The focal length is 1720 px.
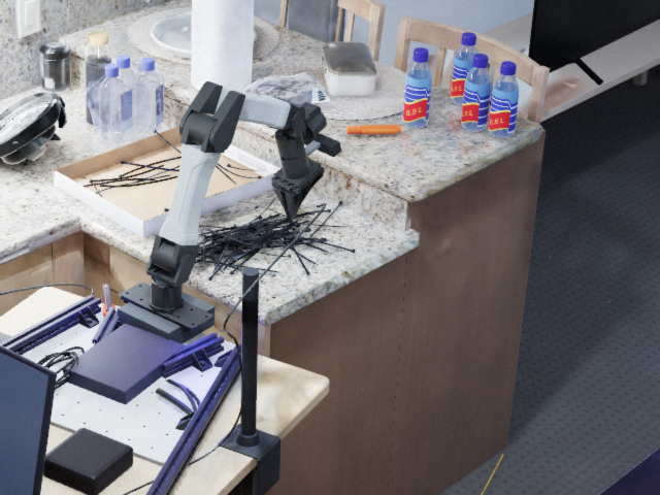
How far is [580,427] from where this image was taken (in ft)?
15.458

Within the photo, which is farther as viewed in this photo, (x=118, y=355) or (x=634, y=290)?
(x=634, y=290)

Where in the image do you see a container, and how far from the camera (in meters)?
(349, 64), 4.148 meters

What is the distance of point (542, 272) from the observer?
545.8cm

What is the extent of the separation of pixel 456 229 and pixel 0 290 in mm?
1051

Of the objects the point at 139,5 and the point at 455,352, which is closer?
the point at 455,352

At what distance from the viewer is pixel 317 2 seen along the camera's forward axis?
15.112ft

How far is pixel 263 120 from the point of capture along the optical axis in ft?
11.516

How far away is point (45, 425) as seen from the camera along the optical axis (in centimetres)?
288.1

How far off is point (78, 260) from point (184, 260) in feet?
1.829

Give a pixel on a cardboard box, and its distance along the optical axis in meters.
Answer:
(138,217), 3.829 meters

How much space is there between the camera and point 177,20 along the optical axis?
4485mm

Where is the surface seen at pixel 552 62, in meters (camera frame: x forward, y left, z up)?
(5.453, -0.703, 0.585)

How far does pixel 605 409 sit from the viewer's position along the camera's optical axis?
15.726 feet

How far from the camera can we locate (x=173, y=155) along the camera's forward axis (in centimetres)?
411.2

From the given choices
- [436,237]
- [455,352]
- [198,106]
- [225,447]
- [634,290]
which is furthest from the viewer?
[634,290]

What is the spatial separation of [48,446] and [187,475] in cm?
27.1

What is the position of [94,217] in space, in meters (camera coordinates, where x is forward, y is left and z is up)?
(3.824, 0.522, 0.067)

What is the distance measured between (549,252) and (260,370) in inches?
92.07

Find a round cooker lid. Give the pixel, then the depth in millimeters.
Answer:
(18,140), 3924 millimeters

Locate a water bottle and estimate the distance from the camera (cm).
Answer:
(499, 106), 397.7 cm
